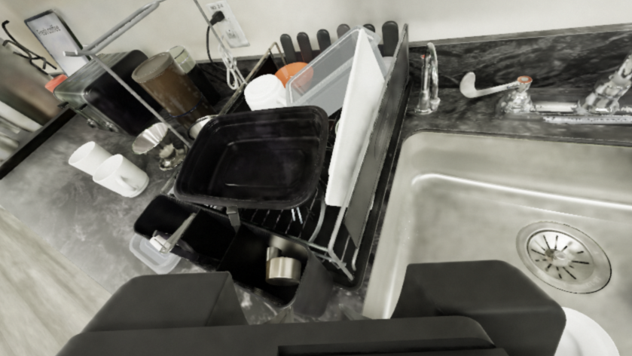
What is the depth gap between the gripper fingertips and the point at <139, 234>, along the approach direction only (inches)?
6.9 in forward.

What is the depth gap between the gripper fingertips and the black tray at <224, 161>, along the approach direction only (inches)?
11.2 in forward.

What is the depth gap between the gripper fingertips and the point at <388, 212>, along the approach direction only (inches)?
10.8 in forward.

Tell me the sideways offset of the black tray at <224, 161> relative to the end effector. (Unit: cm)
Close to 13.8 cm to the left.

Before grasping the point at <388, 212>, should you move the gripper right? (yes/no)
Yes

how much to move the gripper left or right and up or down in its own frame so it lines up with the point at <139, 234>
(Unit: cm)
The sideways and vertical offset from the gripper's axis to the point at <139, 234> is 22.2 cm to the left and 7.3 cm down.

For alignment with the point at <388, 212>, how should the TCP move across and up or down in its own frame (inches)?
Shift 5.7 in to the right and 4.1 in down.

